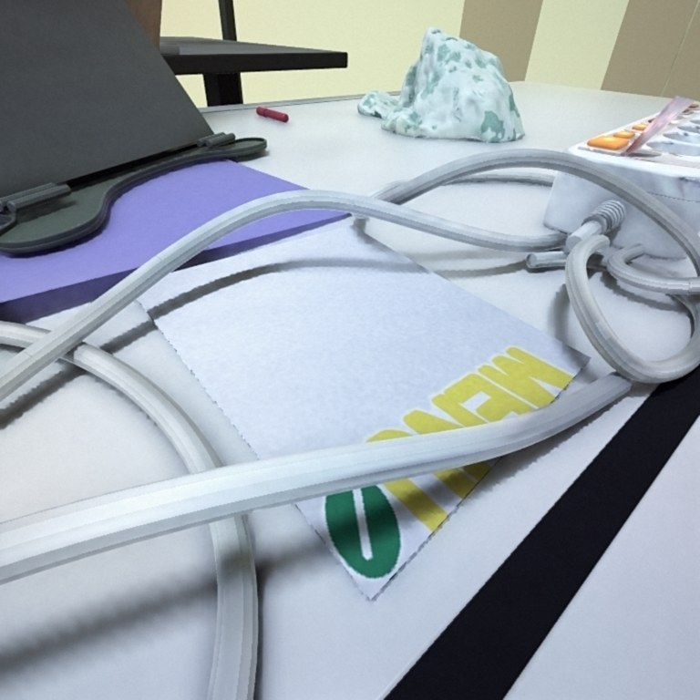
<question>How much is the distance from the cloth at (448, 71) to the light grey cable at (478, 171)? Reply in plain English.</question>
<answer>Approximately 33.3 cm.</answer>
<question>Find the depth of the light grey cable at (478, 171). Reply in plain English.</question>
<answer>18.9 cm, roughly.</answer>
<question>Which sits closer to the camera, pixel (118, 265) or pixel (429, 626), in this frame? Reply in plain English.</question>
<answer>That would be pixel (429, 626).</answer>
<question>Estimate the true distance between pixel (106, 257) and pixel (118, 265). Reply in plain English.</question>
<answer>My estimate is 1.8 cm.</answer>
<question>dist pixel (429, 626) to pixel (178, 269)? Reply in plain English.</question>
<answer>It comes to 18.1 cm.</answer>
<question>Out of the cloth at (448, 71) and pixel (178, 269), which is closer in? Reply in plain English.</question>
<answer>The nearer one is pixel (178, 269).</answer>
